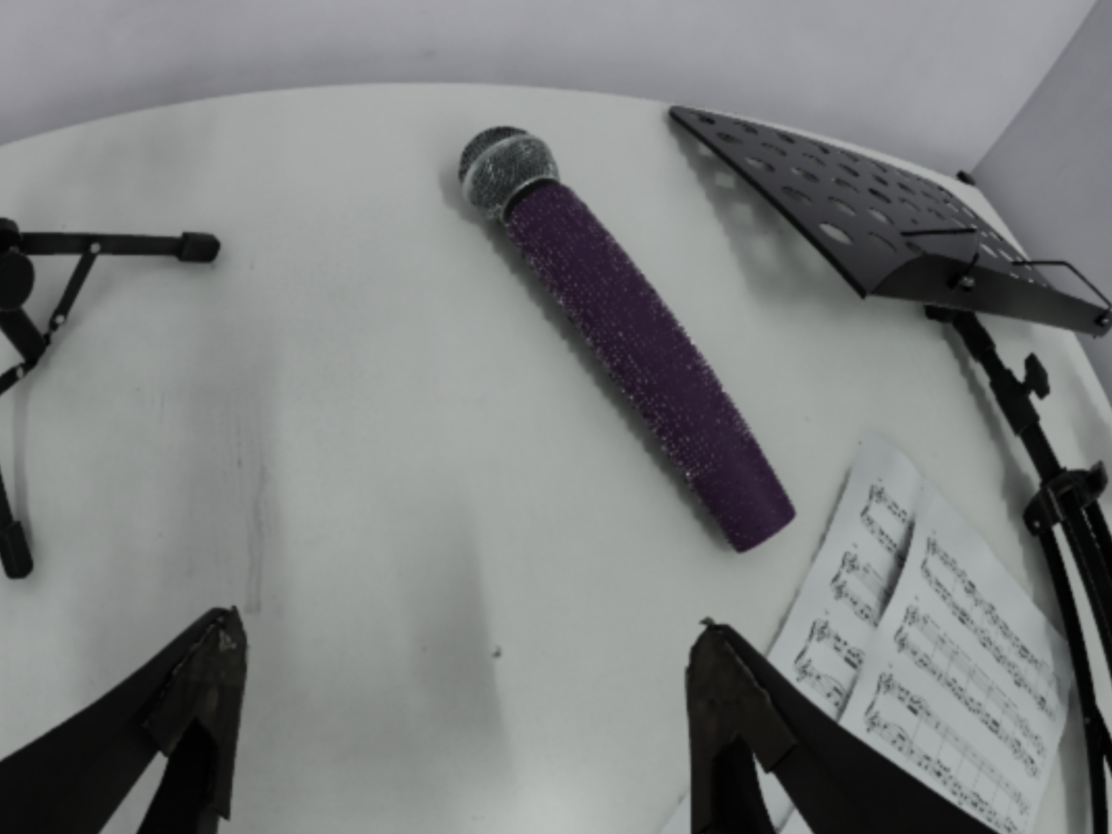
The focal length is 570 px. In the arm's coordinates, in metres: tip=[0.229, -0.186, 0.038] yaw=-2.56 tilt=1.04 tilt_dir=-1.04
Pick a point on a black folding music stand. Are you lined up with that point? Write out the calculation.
Black folding music stand: at (955, 279)
Spot straight below the gripper: (432, 675)
Offset right in the picture ≈ 0.237 m
Offset up in the picture ≈ 0.162 m
Picture right, in the arm's axes = (cos(yaw), sin(yaw)) = (cos(-2.56), sin(-2.56)) = (-0.836, -0.549)
Picture up, in the arm's axes = (-sin(yaw), cos(yaw)) = (0.549, -0.836)
Move = offset right · picture right + offset up · picture up = 0.237 · (-0.836, -0.549) + 0.162 · (0.549, -0.836) = (-0.109, -0.266) m
Goal = tip + move = (0.229, -0.186) + (-0.109, -0.266) = (0.120, -0.452) m
Length of the move = √((-0.109)² + (-0.266)²) = 0.287 m
Lined up (within 0.02 m)? 0.287 ≥ 0.02, so no
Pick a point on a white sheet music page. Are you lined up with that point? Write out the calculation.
White sheet music page: at (864, 536)
Spot straight below the gripper: (432, 675)
Offset right in the picture ≈ 0.207 m
Offset up in the picture ≈ 0.059 m
Picture right, in the arm's axes = (cos(yaw), sin(yaw)) = (cos(-2.56), sin(-2.56)) = (-0.836, -0.549)
Picture up, in the arm's axes = (-sin(yaw), cos(yaw)) = (0.549, -0.836)
Move = offset right · picture right + offset up · picture up = 0.207 · (-0.836, -0.549) + 0.059 · (0.549, -0.836) = (-0.141, -0.163) m
Goal = tip + move = (0.229, -0.186) + (-0.141, -0.163) = (0.088, -0.349) m
Length of the move = √((-0.141)² + (-0.163)²) = 0.216 m
Lined up (within 0.02 m)? 0.216 ≥ 0.02, so no
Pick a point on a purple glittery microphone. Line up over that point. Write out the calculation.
Purple glittery microphone: at (588, 274)
Spot straight below the gripper: (432, 675)
Offset right in the picture ≈ 0.053 m
Offset up in the picture ≈ 0.159 m
Picture right, in the arm's axes = (cos(yaw), sin(yaw)) = (cos(-2.56), sin(-2.56)) = (-0.836, -0.549)
Picture up, in the arm's axes = (-sin(yaw), cos(yaw)) = (0.549, -0.836)
Move = offset right · picture right + offset up · picture up = 0.053 · (-0.836, -0.549) + 0.159 · (0.549, -0.836) = (0.043, -0.162) m
Goal = tip + move = (0.229, -0.186) + (0.043, -0.162) = (0.272, -0.348) m
Length of the move = √(0.043² + (-0.162)²) = 0.168 m
Lined up before moving (within 0.02 m)? 0.168 ≥ 0.02, so no
